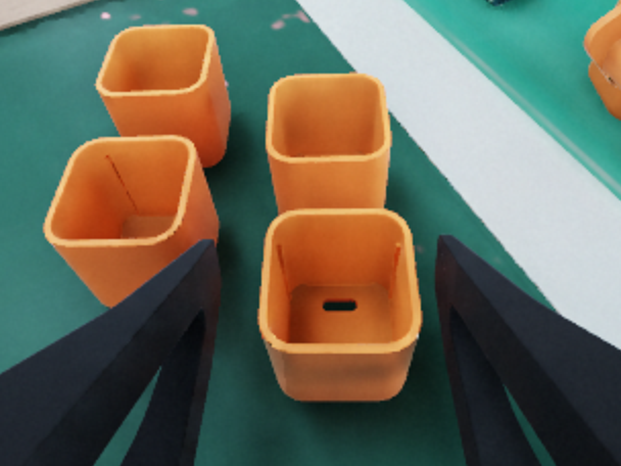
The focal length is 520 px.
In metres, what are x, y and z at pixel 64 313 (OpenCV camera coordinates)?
(-0.066, 0.020, 0.150)

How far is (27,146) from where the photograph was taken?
0.597 ft

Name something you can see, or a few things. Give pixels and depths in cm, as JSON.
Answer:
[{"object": "orange open-top container", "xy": [346, 238], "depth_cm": 12.7}]

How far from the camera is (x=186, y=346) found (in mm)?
106

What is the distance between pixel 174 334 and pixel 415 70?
0.464 feet

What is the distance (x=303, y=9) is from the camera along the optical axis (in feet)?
0.706

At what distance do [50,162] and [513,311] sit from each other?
159 mm

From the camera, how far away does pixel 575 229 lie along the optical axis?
0.153m

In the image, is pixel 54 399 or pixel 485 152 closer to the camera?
pixel 54 399

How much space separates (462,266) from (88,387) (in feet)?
0.198

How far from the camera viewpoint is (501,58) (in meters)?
0.201

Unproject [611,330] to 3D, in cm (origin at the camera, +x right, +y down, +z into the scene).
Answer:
(7.6, 2.3, 13.8)

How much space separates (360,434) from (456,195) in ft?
0.241

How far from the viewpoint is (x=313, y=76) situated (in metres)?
0.142

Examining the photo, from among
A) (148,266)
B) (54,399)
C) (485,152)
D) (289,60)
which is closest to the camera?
(54,399)

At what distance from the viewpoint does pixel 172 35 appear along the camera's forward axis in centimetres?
15.9

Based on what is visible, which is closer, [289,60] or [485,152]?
[485,152]

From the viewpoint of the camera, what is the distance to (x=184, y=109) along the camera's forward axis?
0.146 m
